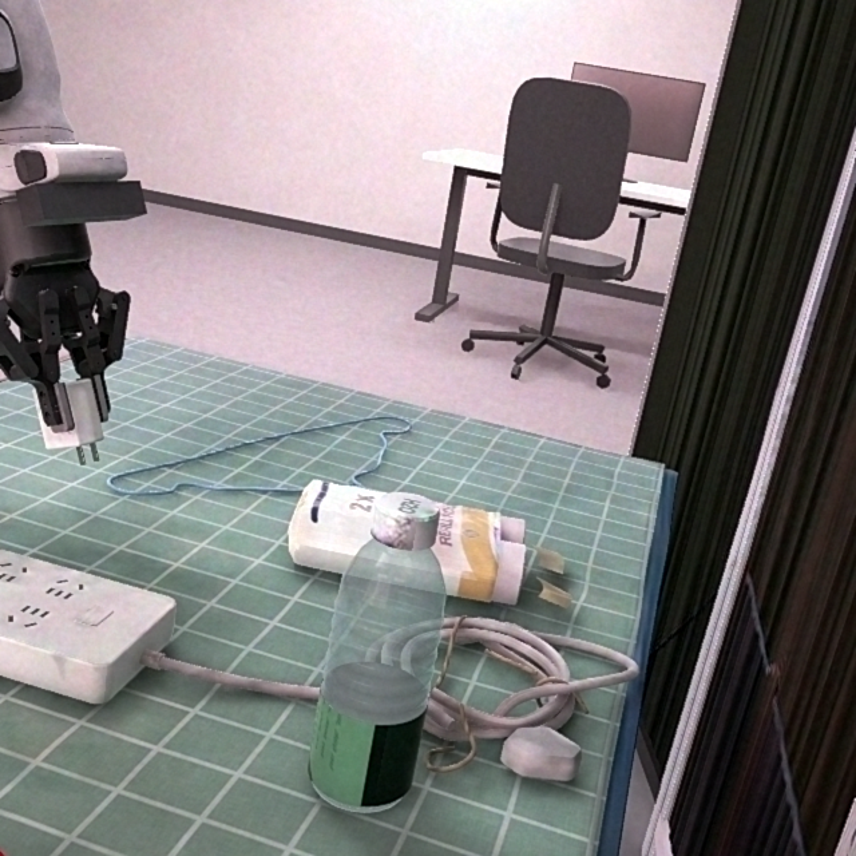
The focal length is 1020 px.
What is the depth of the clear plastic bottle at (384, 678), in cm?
52.4
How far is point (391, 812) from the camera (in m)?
0.538
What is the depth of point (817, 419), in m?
1.072
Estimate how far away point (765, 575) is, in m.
1.148
